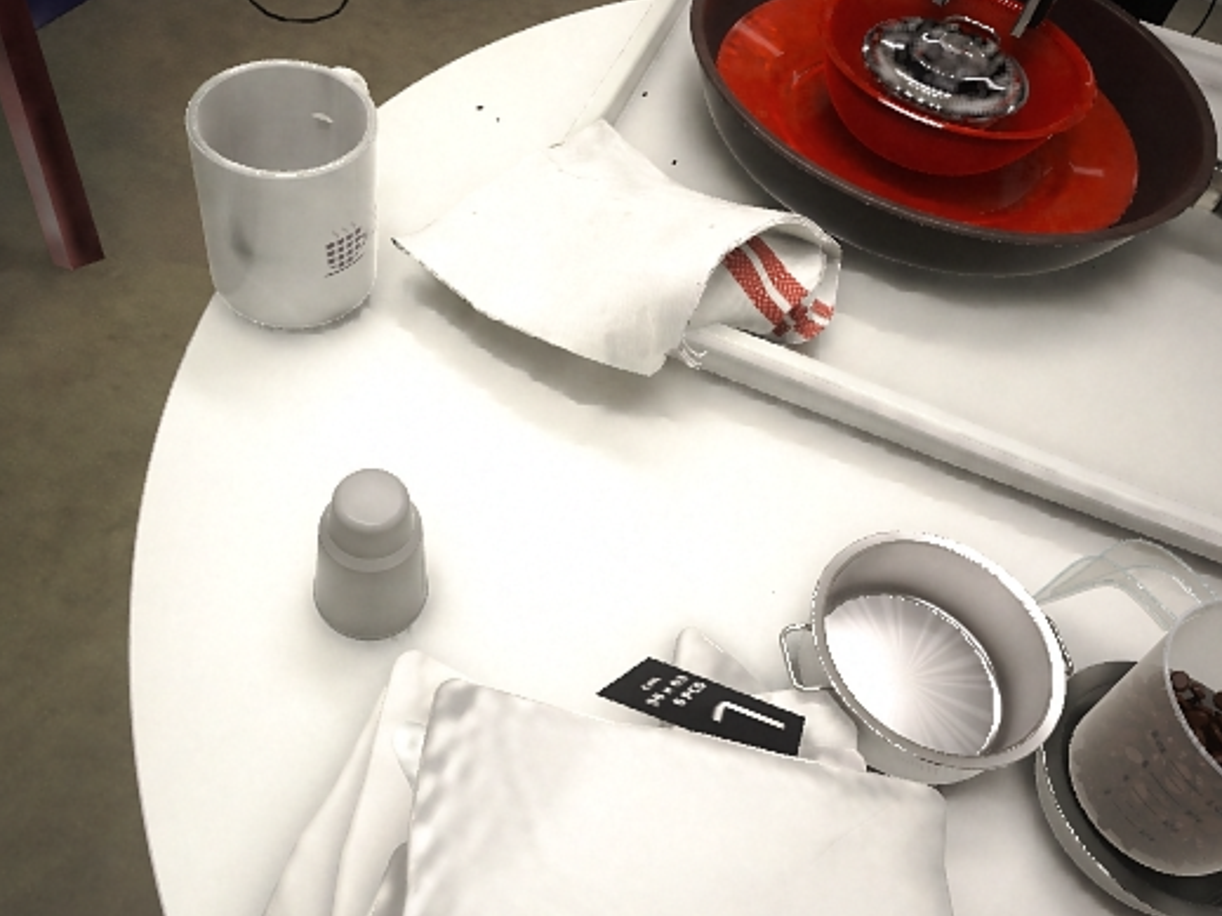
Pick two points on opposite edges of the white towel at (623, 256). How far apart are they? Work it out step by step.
Real span ≈ 18.0 cm
Edges: (481, 188), (802, 341)
Apparent span = √((802 − 481)² + (341 − 188)²) = 356 px
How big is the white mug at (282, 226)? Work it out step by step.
Real span ≈ 12.3 cm
Edges: (282, 59), (282, 327)
Apparent span = 327 − 59 = 268 px
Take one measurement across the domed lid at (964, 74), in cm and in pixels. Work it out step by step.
Real span ≈ 9.6 cm
Edges: (864, 41), (1024, 94)
Apparent span = √((1024 − 864)² + (94 − 41)²) = 169 px
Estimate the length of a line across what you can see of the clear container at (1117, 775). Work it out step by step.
Real span ≈ 11.8 cm
Edges: (1142, 539), (1214, 870)
Apparent span = √((1214 − 1142)² + (870 − 539)²) = 339 px
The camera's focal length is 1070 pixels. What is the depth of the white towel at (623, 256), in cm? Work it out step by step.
Depth = focal length × real span / apparent span = 1070 × 18.0 / 356 = 54.1 cm
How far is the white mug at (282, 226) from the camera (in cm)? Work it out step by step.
Depth = focal length × real span / apparent span = 1070 × 12.3 / 268 = 49.1 cm
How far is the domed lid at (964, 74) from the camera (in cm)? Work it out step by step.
Depth = focal length × real span / apparent span = 1070 × 9.6 / 169 = 60.8 cm
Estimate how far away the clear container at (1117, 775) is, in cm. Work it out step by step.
Depth = focal length × real span / apparent span = 1070 × 11.8 / 339 = 37.2 cm
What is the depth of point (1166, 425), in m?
0.550
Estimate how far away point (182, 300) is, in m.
1.473
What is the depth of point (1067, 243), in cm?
54.1
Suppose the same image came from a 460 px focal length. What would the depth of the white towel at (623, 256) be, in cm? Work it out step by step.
Depth = focal length × real span / apparent span = 460 × 18.0 / 356 = 23.3 cm
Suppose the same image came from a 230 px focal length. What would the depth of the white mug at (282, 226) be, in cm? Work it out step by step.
Depth = focal length × real span / apparent span = 230 × 12.3 / 268 = 10.6 cm
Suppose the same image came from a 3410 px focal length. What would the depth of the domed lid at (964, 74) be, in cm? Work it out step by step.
Depth = focal length × real span / apparent span = 3410 × 9.6 / 169 = 193.7 cm
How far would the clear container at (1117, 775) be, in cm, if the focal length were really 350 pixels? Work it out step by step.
Depth = focal length × real span / apparent span = 350 × 11.8 / 339 = 12.2 cm
